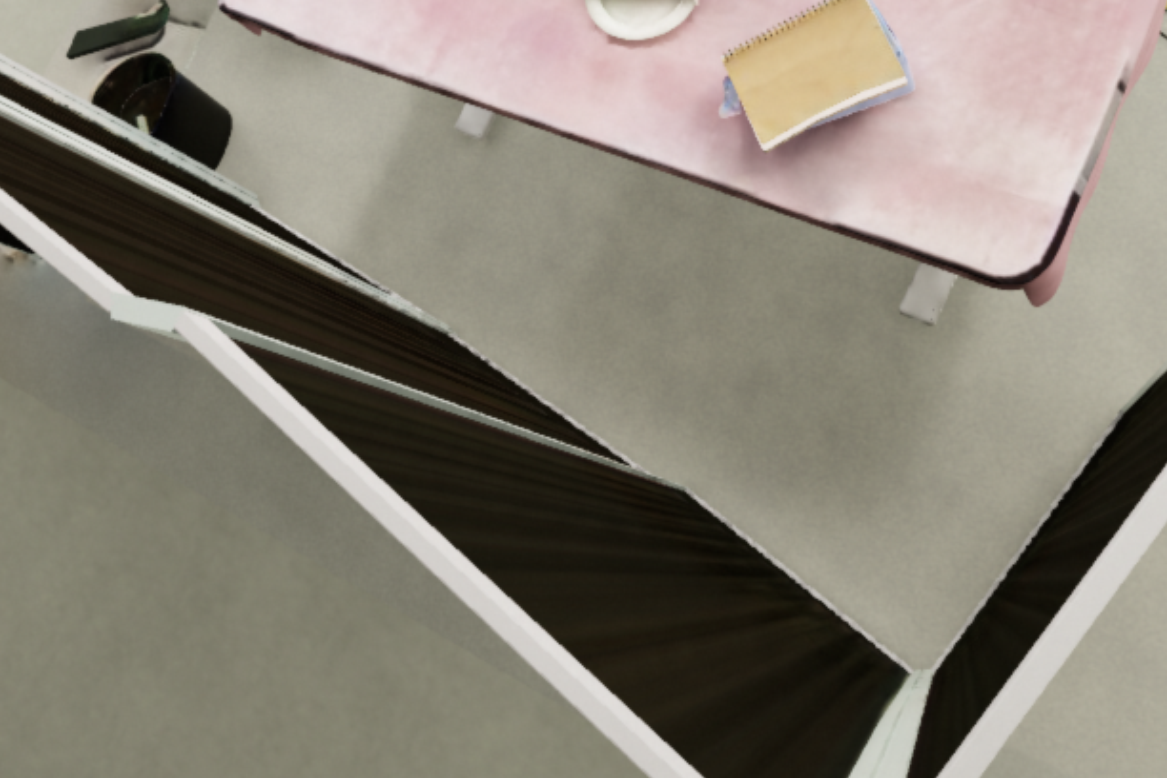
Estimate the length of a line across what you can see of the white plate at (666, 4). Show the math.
True size: about 14.9 cm
Opposite edges: (591, 17), (690, 13)
Size in the image = sqrt((690 - 591)^2 + (17 - 13)^2) = 99 px
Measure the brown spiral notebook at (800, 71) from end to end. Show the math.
True size: about 20.5 cm
Opposite edges: (741, 100), (884, 32)
Size in the image = sqrt((884 - 741)^2 + (100 - 32)^2) = 158 px
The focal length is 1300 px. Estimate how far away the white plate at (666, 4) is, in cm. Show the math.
Distance = focal length * true size / size in the image = 1300 * 14.9 / 99 = 195.7 cm
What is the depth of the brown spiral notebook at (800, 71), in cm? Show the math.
Distance = focal length * true size / size in the image = 1300 * 20.5 / 158 = 168.7 cm
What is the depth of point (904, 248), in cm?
174.4
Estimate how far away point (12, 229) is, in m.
0.918
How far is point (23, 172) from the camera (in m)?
1.150
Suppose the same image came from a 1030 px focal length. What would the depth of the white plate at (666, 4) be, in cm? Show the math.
Distance = focal length * true size / size in the image = 1030 * 14.9 / 99 = 155.0 cm
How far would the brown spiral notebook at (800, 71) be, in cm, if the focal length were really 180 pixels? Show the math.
Distance = focal length * true size / size in the image = 180 * 20.5 / 158 = 23.4 cm
